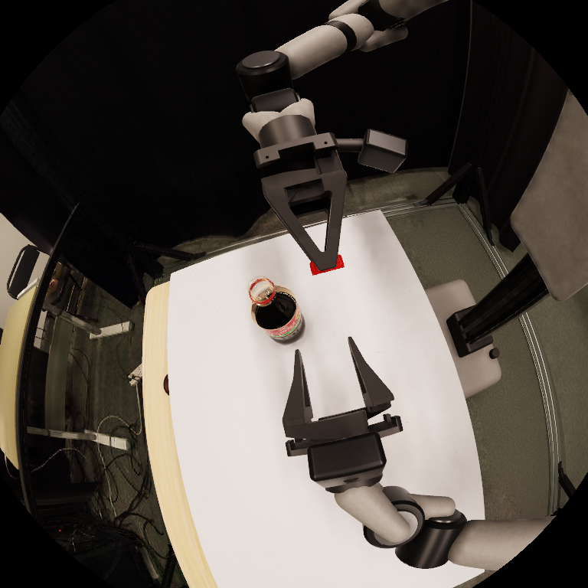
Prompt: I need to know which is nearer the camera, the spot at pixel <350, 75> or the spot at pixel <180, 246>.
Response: the spot at pixel <350, 75>

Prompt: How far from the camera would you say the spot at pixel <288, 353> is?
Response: 0.373 m

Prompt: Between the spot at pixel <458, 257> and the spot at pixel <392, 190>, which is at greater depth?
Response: the spot at pixel <392, 190>

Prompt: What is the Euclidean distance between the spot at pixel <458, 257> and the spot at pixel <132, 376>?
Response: 1.970 m

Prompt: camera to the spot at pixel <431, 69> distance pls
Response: 0.712 m

